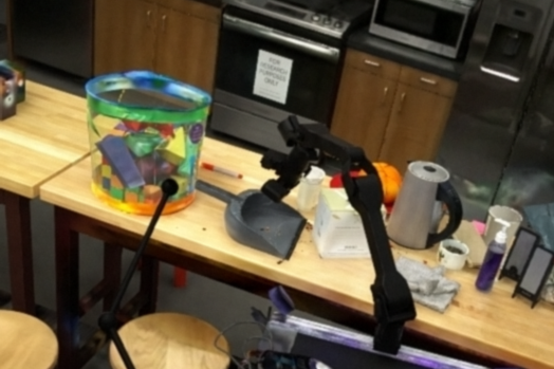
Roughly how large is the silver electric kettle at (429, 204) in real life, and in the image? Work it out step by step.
Physical size ~ 24.5 cm
Opposite edges: (415, 249), (442, 167)
Apparent size = sqrt((442 - 415)**2 + (249 - 167)**2) = 86 px
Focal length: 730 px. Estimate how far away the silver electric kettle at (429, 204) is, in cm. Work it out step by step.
Distance = focal length * physical size / apparent size = 730 * 24.5 / 86 = 208.0 cm
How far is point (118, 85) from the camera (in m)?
2.05
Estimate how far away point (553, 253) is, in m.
1.90
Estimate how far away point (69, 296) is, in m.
2.21
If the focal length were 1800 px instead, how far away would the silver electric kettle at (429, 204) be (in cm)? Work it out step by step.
Distance = focal length * physical size / apparent size = 1800 * 24.5 / 86 = 512.8 cm
